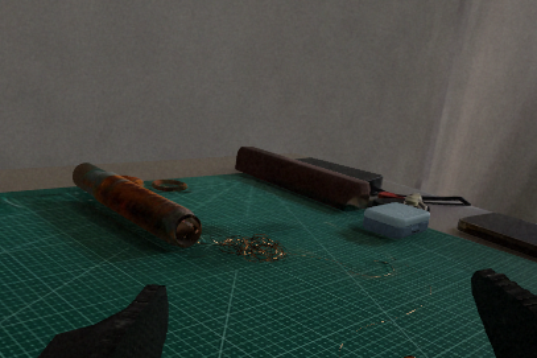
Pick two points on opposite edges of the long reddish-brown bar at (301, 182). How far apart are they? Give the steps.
True span ~ 3.6 cm
Edge pixels: (298, 194), (307, 164)
Span in pixels = sqrt((307 - 298)**2 + (194 - 164)**2) = 31 px
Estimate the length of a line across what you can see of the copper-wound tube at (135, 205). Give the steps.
True span ~ 2.8 cm
Edge pixels: (129, 219), (144, 187)
Span in pixels = sqrt((144 - 129)**2 + (219 - 187)**2) = 35 px
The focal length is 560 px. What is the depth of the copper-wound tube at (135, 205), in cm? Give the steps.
Distance from the camera = focal length * true span / span in pixels = 560 * 2.8 / 35 = 44.8 cm
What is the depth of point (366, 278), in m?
0.408
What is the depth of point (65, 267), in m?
0.366
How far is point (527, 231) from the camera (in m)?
0.548
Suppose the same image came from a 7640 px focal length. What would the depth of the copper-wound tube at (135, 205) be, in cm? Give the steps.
Distance from the camera = focal length * true span / span in pixels = 7640 * 2.8 / 35 = 611.2 cm
